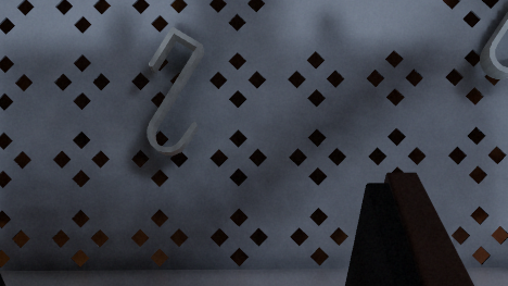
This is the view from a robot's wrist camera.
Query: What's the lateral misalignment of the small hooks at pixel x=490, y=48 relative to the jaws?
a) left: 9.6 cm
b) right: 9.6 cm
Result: b
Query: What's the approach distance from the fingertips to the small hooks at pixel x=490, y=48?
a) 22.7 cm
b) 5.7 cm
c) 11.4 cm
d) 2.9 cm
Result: c
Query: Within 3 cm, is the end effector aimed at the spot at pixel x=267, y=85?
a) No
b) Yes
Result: a
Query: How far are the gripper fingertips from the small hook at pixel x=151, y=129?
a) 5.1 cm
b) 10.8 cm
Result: b
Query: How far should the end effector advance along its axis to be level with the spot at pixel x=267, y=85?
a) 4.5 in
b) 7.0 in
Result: a
